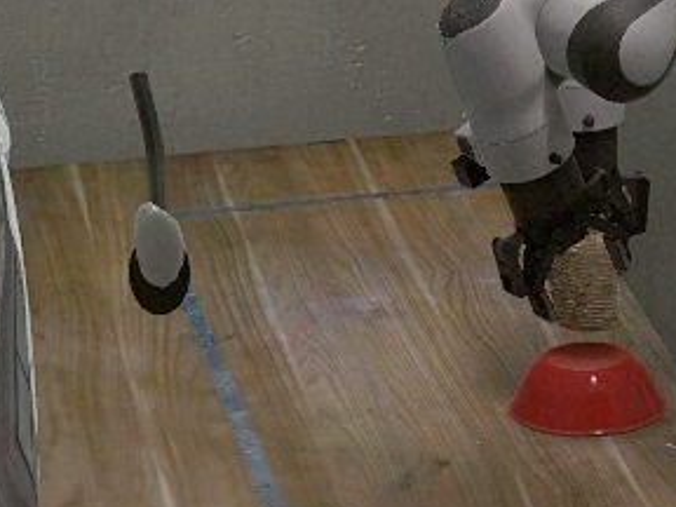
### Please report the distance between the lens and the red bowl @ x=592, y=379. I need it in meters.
4.39 m

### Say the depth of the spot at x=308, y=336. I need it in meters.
4.69 m

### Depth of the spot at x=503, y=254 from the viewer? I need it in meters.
4.13 m

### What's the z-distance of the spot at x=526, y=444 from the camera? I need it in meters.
4.37 m

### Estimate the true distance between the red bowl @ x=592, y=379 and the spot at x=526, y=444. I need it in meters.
0.10 m

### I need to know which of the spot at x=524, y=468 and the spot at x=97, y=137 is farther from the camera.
The spot at x=97, y=137

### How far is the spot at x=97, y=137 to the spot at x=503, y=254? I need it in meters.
1.25 m

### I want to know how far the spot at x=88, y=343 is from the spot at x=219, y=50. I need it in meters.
0.68 m

